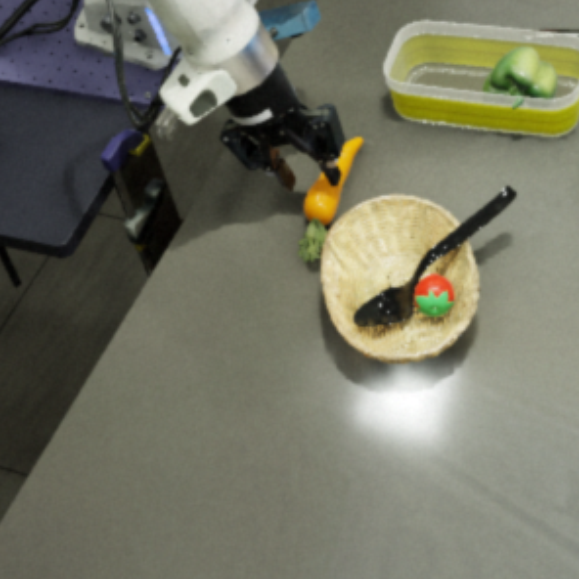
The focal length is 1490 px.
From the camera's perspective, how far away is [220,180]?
1792mm

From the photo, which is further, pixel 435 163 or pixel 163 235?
pixel 163 235

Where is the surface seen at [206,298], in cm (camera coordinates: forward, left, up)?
(167.7, 9.3, -1.0)

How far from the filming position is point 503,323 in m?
1.578

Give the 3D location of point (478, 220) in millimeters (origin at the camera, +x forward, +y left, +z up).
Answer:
(1595, -202, 74)

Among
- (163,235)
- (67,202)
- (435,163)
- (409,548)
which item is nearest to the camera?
(409,548)

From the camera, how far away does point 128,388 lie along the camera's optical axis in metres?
1.614

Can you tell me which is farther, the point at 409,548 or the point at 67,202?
the point at 67,202

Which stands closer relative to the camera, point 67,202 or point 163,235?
point 67,202

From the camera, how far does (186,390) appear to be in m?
1.598

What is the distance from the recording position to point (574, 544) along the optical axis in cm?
139.3

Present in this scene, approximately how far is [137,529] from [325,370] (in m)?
0.260

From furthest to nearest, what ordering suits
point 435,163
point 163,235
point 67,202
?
point 163,235, point 67,202, point 435,163

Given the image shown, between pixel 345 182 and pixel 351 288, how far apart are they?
0.586 ft

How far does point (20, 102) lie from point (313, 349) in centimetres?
70.0

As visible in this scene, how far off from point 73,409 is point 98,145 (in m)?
0.505

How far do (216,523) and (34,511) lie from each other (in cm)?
19.5

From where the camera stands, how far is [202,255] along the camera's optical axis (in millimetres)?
1720

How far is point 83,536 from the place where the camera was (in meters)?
1.502

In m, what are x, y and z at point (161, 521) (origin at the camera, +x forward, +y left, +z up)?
(1.496, 0.129, -0.233)

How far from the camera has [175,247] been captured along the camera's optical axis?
173.5cm

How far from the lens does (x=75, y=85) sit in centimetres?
206.7

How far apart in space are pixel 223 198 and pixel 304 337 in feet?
0.793
